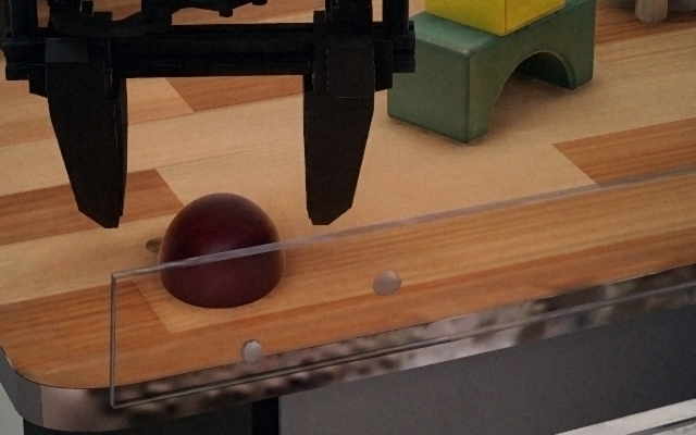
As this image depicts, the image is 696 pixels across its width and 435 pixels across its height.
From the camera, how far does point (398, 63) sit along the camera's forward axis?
0.577m

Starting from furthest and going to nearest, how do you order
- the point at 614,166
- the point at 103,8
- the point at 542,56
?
the point at 103,8 → the point at 542,56 → the point at 614,166

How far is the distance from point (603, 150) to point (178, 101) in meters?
0.126

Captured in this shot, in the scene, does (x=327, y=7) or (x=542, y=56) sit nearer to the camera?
(x=327, y=7)

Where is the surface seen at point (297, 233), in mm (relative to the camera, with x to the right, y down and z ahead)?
(-13, 4, 620)

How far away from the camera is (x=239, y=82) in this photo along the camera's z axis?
2.325 ft

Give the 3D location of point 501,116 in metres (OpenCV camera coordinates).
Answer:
(0.044, -0.029, 0.685)

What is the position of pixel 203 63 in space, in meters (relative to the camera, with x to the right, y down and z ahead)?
(-0.035, -0.037, 0.577)

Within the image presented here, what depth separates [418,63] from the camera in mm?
667

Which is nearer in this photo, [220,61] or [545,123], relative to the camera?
[220,61]

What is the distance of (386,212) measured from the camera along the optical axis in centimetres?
63.1

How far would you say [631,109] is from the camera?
68.9cm

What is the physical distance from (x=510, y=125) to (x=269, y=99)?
72mm

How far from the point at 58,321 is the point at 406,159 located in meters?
0.126

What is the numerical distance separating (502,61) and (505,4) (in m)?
0.018

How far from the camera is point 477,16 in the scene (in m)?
0.665

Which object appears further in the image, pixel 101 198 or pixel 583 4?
pixel 583 4

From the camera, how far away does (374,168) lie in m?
0.655

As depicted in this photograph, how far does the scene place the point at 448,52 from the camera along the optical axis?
65.8cm

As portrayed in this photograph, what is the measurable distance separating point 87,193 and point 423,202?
0.099 m

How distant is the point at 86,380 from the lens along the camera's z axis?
0.554m

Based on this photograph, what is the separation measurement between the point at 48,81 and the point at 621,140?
0.180 m

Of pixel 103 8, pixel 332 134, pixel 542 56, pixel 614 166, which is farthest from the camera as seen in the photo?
pixel 103 8
